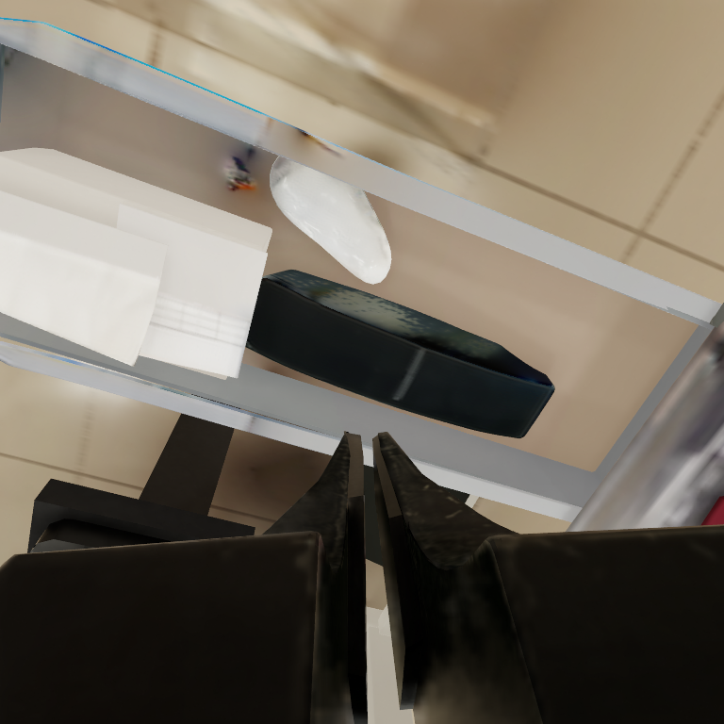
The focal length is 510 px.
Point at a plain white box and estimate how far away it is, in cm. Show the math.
Pixel: (81, 284)
Edges: (50, 332), (87, 218)
Apparent size = √((87 − 50)² + (332 − 218)²) = 120 px
Real size ≈ 4.6 cm
Distance = focal length × real size / apparent size = 510 × 4.6 / 120 = 19.6 cm
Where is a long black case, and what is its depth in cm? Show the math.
Pixel: (402, 371)
Edges: (383, 403), (416, 311)
Apparent size = √((416 − 383)² + (403 − 311)²) = 98 px
Real size ≈ 4.7 cm
Distance = focal length × real size / apparent size = 510 × 4.7 / 98 = 24.5 cm
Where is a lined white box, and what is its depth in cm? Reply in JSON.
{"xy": [190, 295], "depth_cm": 19.7}
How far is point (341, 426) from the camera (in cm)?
23.7
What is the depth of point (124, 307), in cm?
19.2
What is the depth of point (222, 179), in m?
0.215
